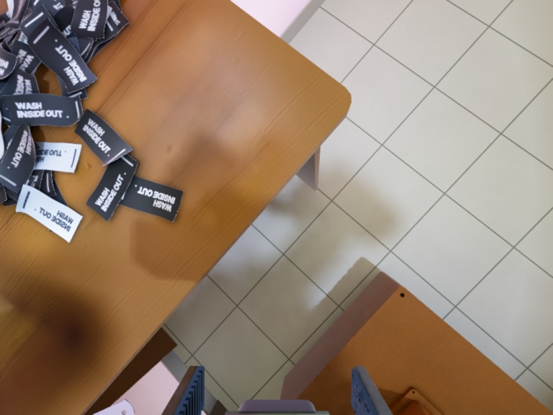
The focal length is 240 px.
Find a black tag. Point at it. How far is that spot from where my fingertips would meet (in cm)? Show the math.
Where the fingertips would meet: pixel (276, 385), depth ≈ 14.6 cm
Black tag: pixel (150, 192), depth ≈ 30.1 cm
Forward = object depth - fingertip depth = 30.1 - 14.6 = 15.5 cm
Right of the fingertips ≈ -15.8 cm
Down from the fingertips ≈ -12.7 cm
Distance = √(forward² + right² + down²) = √(15.5² + (-15.8)² + (-12.7)²) = 25.5 cm
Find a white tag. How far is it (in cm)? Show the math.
Position in the image: (47, 215)
Opposite edges: (19, 195), (76, 229)
Size in pixels = √((76 - 19)² + (229 - 195)²) = 66 px
Actual size ≈ 8.4 cm
Depth = focal length × actual size / size in pixels = 240 × 8.4 / 66 = 30.5 cm
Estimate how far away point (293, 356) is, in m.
0.982
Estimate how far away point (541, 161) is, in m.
0.880
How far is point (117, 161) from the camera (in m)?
0.308
